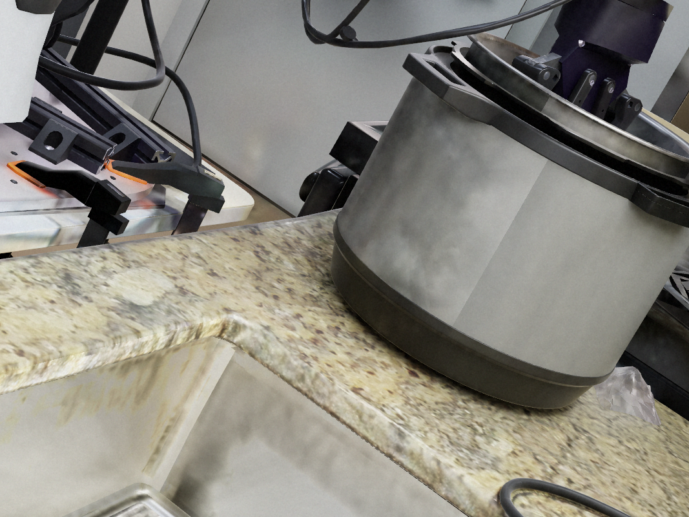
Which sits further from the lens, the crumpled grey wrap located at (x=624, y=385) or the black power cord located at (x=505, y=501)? The farther one is the crumpled grey wrap.
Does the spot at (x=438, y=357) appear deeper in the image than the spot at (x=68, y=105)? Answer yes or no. No.
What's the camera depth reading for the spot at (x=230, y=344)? 35.6 in, roughly.
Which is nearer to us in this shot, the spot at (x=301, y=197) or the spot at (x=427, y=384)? It looks like the spot at (x=427, y=384) is nearer.
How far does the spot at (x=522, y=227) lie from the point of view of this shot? The depth is 35.6 in.
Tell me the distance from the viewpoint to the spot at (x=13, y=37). Around 38.9 in.
